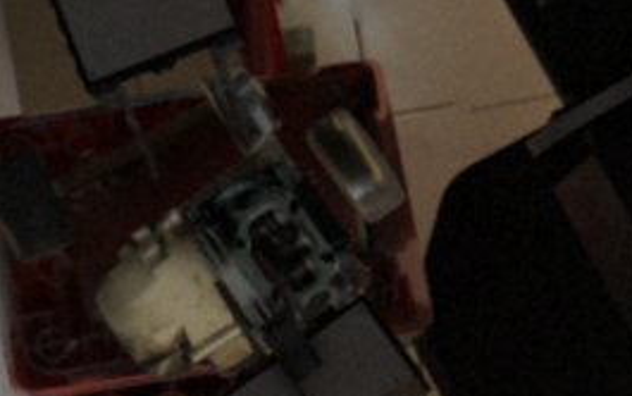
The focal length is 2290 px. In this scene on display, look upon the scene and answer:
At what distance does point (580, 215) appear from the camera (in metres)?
2.00

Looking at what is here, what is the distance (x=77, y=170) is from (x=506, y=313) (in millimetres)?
692

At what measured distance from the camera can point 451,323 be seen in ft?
8.79

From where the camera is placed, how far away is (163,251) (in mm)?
2114

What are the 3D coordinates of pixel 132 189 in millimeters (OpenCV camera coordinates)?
(-179, -8, 2225)

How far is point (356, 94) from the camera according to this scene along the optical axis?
2.24 metres

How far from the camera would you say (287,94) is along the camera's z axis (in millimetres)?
2239

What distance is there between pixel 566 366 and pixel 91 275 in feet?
2.29

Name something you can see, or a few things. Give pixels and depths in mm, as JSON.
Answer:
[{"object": "dark grey rubber mallet", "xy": [27, 230], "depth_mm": 2154}]

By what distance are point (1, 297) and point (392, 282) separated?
0.38 m

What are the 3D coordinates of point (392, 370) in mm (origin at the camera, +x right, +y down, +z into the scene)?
(58, 132, 1753)

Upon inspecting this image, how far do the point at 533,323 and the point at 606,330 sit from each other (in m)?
0.09

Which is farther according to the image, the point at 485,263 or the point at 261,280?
the point at 485,263

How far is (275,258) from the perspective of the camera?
1.87 metres

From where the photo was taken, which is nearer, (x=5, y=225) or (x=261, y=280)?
(x=261, y=280)

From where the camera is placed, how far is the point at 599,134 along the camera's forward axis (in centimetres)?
190.9

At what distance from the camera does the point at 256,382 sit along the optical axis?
178.1cm
